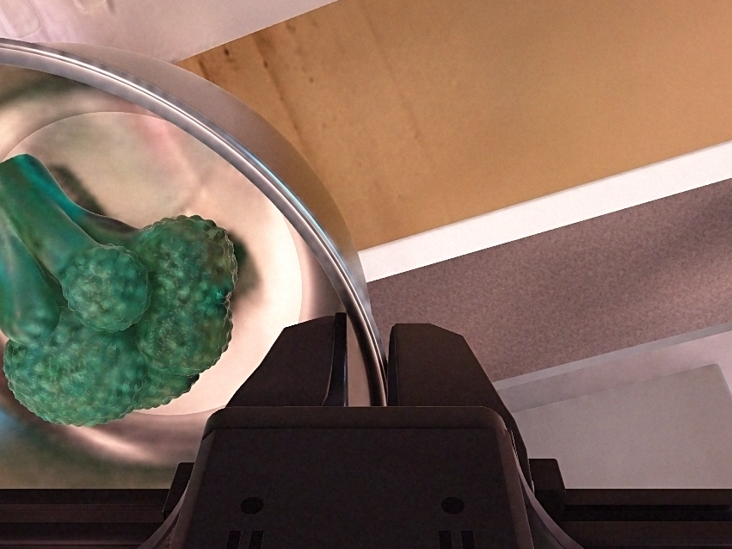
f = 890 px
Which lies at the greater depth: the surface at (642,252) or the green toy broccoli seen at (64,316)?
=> surface at (642,252)
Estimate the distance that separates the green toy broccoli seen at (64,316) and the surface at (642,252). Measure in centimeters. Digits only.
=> 68
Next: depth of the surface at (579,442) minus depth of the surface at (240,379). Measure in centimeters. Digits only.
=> 38
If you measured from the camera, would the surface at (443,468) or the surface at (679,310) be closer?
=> surface at (443,468)
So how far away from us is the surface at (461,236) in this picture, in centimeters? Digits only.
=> 31
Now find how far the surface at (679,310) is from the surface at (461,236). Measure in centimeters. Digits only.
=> 55
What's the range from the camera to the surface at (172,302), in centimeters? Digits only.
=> 17
